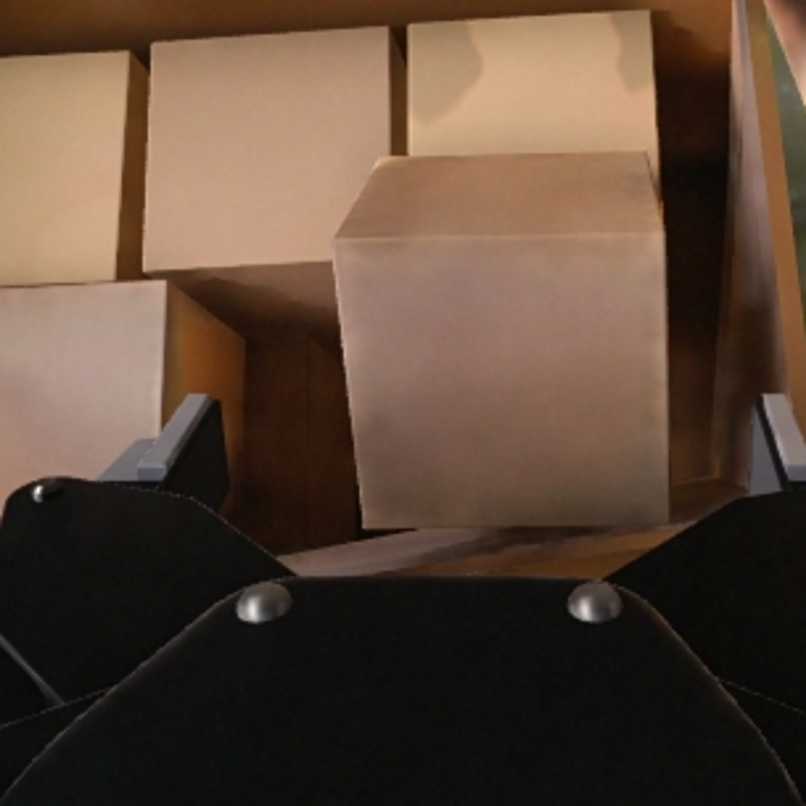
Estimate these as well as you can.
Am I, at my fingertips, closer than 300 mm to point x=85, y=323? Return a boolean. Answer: true
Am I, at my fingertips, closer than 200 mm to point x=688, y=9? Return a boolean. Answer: true
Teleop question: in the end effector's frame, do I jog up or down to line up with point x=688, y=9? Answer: up
